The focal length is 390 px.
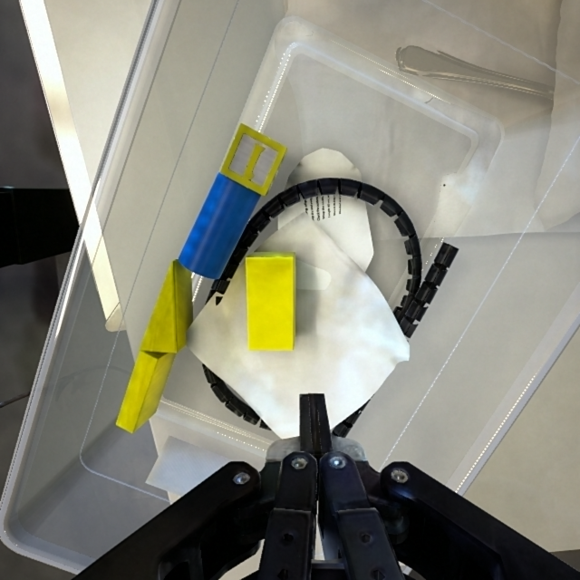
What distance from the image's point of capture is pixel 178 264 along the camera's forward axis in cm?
24.8

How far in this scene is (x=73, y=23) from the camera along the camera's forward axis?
238 mm

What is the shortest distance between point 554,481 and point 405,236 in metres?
0.244

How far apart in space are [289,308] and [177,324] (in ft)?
0.237

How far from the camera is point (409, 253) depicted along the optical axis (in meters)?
0.254

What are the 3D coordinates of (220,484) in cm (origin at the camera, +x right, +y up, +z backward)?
(-2.1, -5.8, -11.7)

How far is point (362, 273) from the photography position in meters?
0.260

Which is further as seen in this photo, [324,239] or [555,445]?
[555,445]

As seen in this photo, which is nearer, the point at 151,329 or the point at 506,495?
the point at 151,329

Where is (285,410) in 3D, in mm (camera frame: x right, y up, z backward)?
(-4, -87, -283)

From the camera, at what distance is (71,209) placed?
719 millimetres

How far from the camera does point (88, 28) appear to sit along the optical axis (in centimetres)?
23.8

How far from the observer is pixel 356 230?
10.20 inches

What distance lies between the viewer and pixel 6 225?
0.565 m

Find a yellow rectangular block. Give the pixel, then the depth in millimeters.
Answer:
(146, 405), 269 millimeters

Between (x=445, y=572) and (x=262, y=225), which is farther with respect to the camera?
(x=262, y=225)

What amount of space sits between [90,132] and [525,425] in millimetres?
377

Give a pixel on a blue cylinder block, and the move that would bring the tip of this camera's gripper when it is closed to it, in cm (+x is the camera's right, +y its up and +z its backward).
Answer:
(213, 239), offset (-5.4, 8.3, -6.0)

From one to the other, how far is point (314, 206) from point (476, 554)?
0.656 feet

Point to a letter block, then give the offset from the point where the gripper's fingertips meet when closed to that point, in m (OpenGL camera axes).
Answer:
[245,153], offset (-0.034, 0.130, -0.048)

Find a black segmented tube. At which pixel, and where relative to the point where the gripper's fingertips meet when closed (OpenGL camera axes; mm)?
(237, 256), offset (-43, 76, -83)
